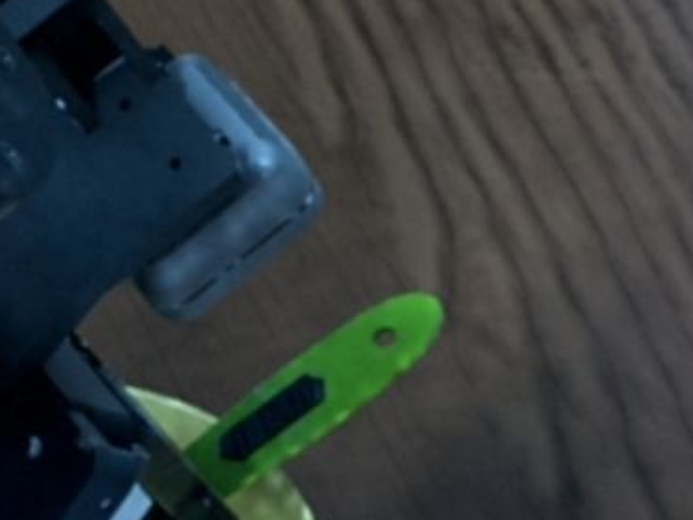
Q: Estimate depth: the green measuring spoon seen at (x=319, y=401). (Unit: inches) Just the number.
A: 38.9
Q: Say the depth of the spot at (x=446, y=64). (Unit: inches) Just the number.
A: 45.8
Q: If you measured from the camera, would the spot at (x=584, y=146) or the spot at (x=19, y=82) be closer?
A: spot at (x=19, y=82)
